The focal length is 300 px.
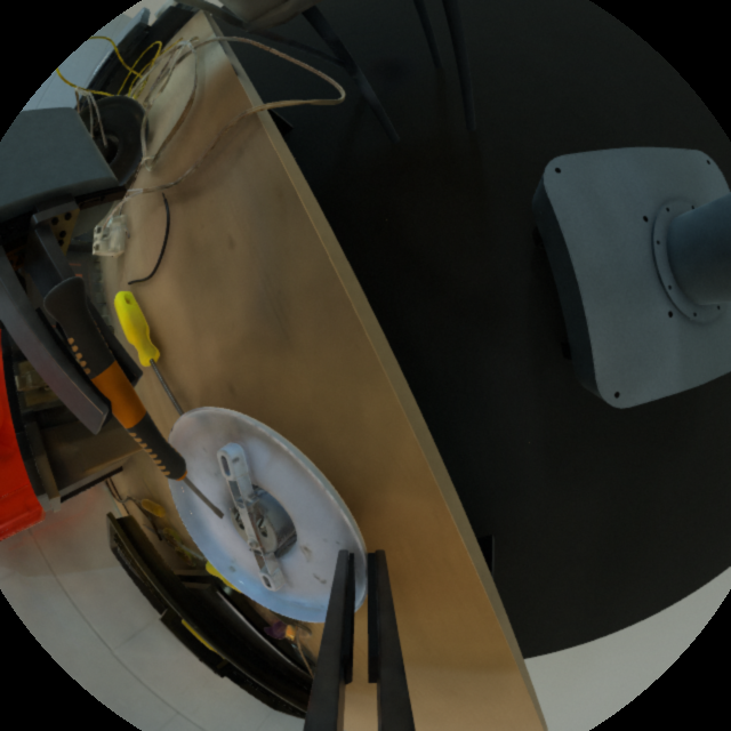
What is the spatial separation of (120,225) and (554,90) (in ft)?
4.150

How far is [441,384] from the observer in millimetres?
871

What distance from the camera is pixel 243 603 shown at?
0.779 feet

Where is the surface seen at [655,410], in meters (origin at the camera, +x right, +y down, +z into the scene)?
(0.932, 0.145, 0.617)

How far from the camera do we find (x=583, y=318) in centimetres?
42.9

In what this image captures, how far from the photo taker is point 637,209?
33.2 cm

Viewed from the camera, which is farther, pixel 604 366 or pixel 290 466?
pixel 604 366

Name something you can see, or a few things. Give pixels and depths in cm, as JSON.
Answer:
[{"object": "yellow screwdriver", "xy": [136, 324], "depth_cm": 20.2}, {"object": "black tool tray", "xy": [235, 655], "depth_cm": 19.2}, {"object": "white cable", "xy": [275, 103], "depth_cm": 14.3}, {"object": "white connector", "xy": [111, 244], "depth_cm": 21.3}]

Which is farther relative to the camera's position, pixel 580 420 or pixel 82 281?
pixel 580 420

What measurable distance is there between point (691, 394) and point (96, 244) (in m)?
1.437

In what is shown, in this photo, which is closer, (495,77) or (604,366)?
(604,366)

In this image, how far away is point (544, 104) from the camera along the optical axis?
58.1 cm

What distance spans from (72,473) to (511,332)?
3.091 feet

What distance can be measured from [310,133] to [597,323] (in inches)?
45.17

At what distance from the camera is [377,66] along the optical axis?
743mm

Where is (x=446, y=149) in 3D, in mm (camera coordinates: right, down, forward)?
(257, -690, 742)

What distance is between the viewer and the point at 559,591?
2.593ft

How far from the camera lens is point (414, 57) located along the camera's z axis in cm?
68.7
